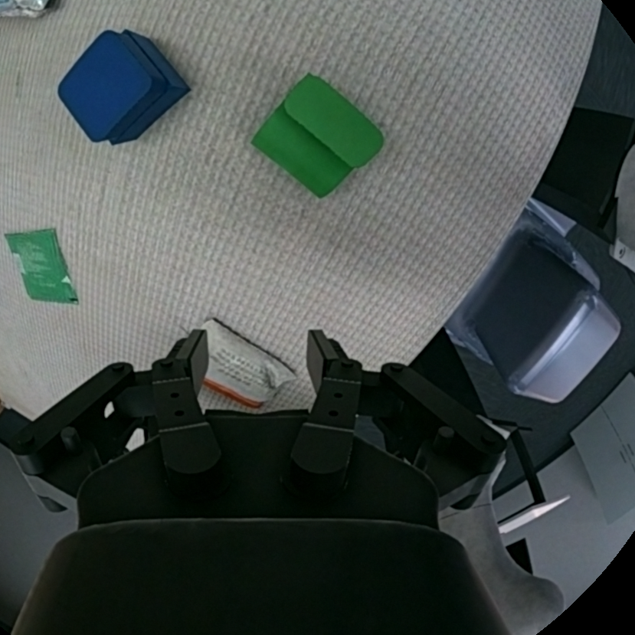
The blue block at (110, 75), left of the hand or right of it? It's left for the blue block at (110, 75).
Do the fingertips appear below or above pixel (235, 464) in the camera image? The fingertips appear above pixel (235, 464) in the camera image.
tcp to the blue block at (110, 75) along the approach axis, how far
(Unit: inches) 1.0 in from the fingertips.
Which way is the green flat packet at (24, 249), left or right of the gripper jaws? Pretty sure it's left.
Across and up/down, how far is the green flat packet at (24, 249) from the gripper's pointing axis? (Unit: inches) The alignment correction needed for the green flat packet at (24, 249) in the tool frame is 11.1 in left and 1.9 in up.
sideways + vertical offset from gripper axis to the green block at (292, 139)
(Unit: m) The gripper should go 0.023 m right and 0.116 m up.
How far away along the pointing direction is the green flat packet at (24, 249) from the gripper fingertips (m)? That'd be 0.147 m.
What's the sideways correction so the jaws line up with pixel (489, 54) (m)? 0.183 m right, approximately.
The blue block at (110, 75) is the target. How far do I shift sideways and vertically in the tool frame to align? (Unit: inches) You'd move 3.6 in left and 6.4 in up.
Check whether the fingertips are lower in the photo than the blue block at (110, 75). Yes.
